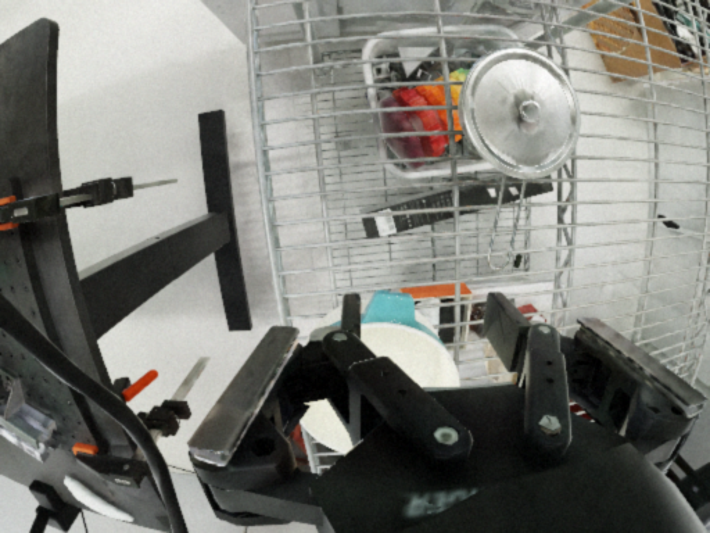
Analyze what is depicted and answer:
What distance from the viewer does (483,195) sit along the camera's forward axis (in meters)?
0.730

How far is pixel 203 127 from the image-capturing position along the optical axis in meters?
0.828

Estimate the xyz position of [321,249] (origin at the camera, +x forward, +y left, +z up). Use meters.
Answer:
(1.028, 0.097, 0.049)

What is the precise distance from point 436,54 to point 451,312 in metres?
0.562

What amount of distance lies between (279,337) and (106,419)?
325 millimetres

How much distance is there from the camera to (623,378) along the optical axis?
9.2 centimetres

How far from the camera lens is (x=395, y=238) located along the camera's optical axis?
281mm

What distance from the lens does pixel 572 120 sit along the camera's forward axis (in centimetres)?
22.5

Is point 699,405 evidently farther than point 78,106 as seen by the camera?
No

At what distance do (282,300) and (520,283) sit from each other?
2.005 feet

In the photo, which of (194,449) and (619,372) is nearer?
(194,449)

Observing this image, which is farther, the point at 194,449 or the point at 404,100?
the point at 404,100

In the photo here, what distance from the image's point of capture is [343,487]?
0.217ft

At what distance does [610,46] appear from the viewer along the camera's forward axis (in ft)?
2.567

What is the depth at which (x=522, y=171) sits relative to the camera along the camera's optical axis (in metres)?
0.235

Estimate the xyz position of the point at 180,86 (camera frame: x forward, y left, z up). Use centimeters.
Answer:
(88.6, 50.9, 52.5)

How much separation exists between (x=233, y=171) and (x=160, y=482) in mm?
986
